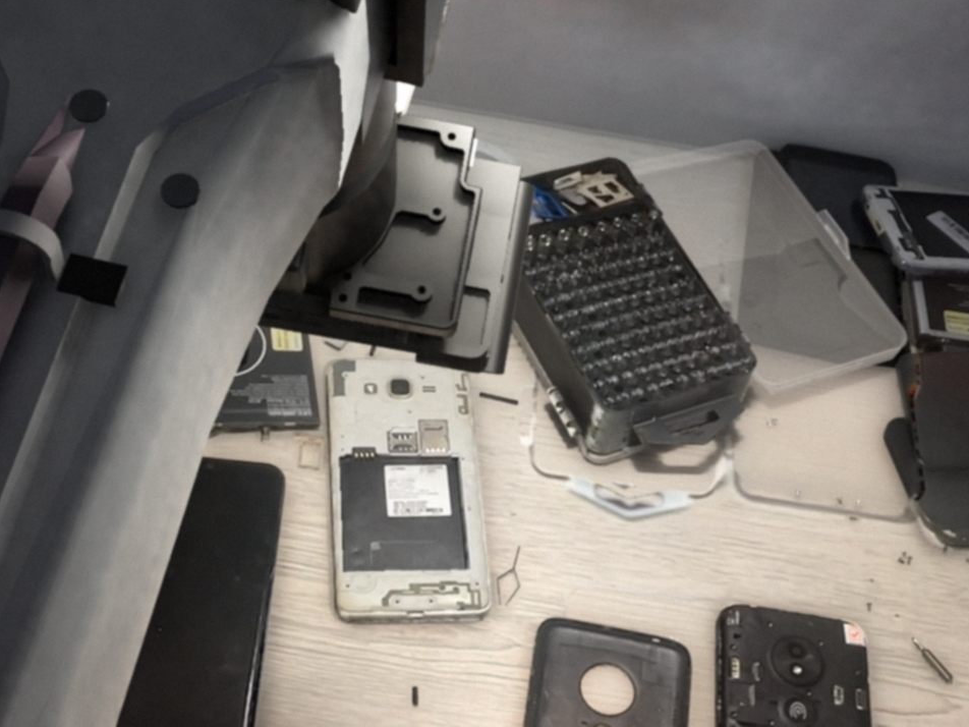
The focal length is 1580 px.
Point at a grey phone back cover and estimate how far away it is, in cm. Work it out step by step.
Location: (659, 668)
Edges: (530, 672), (692, 672)
Size in pixels = 692 - 530 = 162 px
Physical size ≈ 7.5 cm
Distance from the camera = focal length × physical size / size in pixels = 1580 × 7.5 / 162 = 73.1 cm
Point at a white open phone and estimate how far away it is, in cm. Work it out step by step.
Location: (399, 504)
Edges: (332, 493), (480, 487)
Size in pixels = √((480 - 332)² + (493 - 487)²) = 148 px
Physical size ≈ 7.2 cm
Distance from the camera = focal length × physical size / size in pixels = 1580 × 7.2 / 148 = 76.9 cm
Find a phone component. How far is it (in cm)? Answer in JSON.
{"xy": [943, 306], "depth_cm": 88.3}
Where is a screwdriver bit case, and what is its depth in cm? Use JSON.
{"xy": [694, 278], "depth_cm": 82.4}
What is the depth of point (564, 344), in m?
0.79
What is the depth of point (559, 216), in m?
0.86
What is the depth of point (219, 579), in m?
0.72
